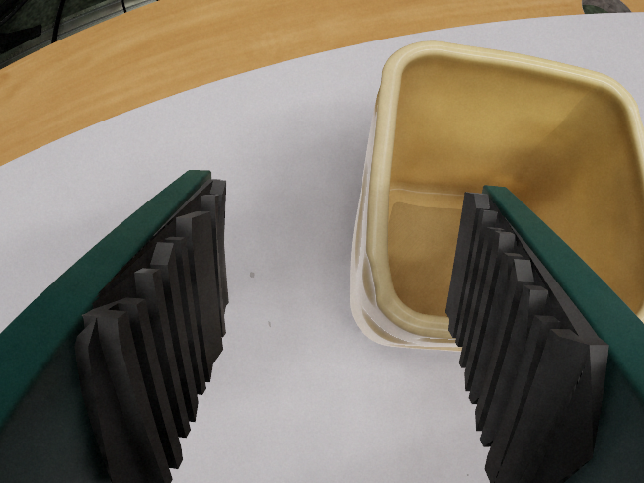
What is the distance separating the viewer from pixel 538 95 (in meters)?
0.136

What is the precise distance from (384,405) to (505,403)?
0.167 m

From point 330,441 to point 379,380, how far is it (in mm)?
36

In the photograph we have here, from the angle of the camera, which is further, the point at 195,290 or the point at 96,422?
the point at 195,290

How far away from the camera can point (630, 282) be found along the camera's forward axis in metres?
0.117

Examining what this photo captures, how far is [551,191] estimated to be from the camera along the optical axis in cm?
18.2

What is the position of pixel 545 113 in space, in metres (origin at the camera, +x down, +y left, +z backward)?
(-0.044, -0.074, -0.144)

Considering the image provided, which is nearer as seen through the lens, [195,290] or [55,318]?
[55,318]

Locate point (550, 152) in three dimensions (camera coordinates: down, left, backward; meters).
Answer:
(-0.036, -0.088, -0.170)

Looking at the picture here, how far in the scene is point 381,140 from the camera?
0.116 meters

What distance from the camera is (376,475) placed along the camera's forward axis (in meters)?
0.198

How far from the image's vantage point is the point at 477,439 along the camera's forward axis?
0.657ft

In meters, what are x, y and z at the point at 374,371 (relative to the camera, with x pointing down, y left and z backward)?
(0.059, -0.024, -0.210)

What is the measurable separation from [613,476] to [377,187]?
0.293ft

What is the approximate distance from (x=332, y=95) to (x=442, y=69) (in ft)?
0.384

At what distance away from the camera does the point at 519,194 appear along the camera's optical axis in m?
0.209

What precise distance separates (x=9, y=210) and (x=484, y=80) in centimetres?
25.0

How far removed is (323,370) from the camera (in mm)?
210

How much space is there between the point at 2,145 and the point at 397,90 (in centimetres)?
27.7

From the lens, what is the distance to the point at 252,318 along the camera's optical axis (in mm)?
217
